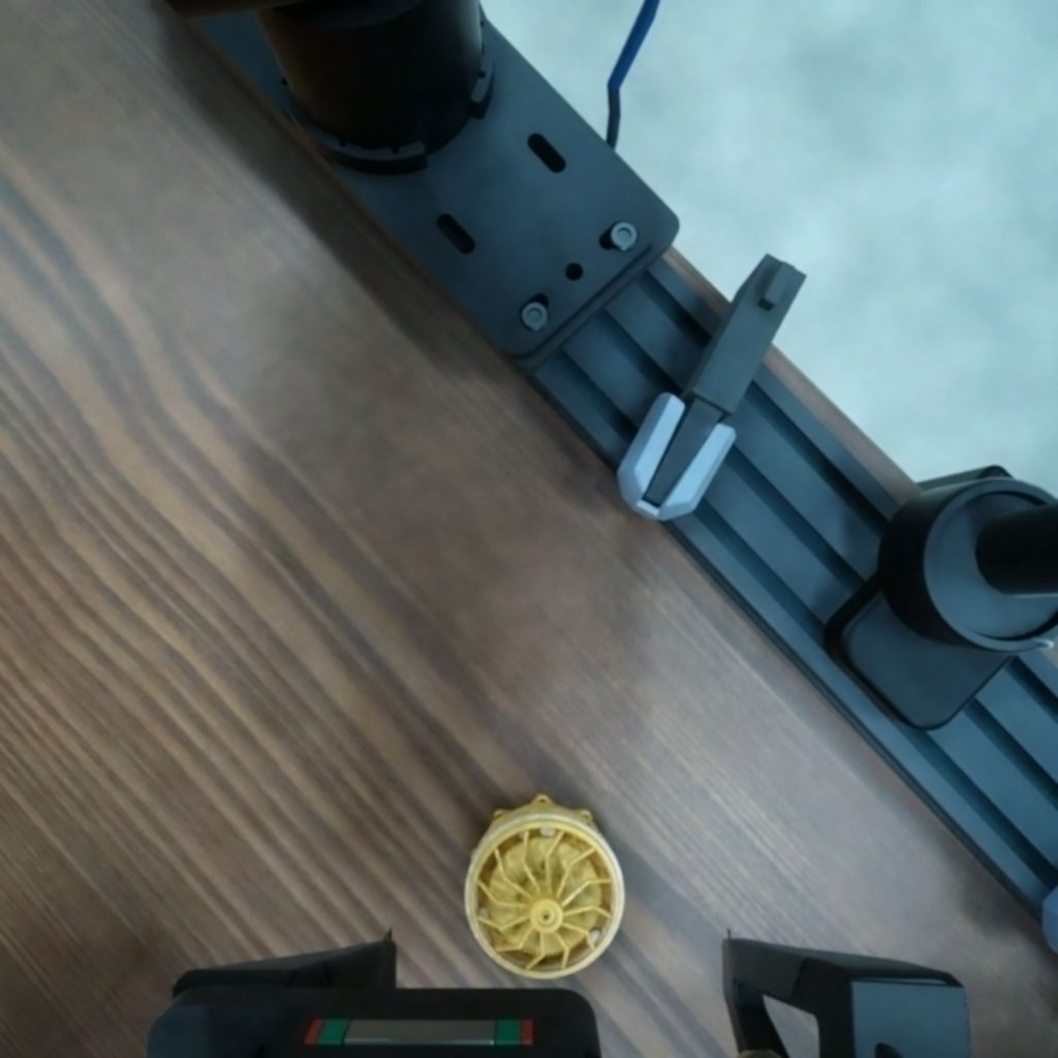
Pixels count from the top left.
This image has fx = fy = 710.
[request] How wide do my fingers need to spread to hold the small yellow round toy near [525, 918]? Reply in plain English.
[reply] I'd put it at 5.0 cm.
[request] For this image, determine the depth of the small yellow round toy near [525, 918]. Reply in plain English.
[reply] It's roughly 21.8 cm from the lens.
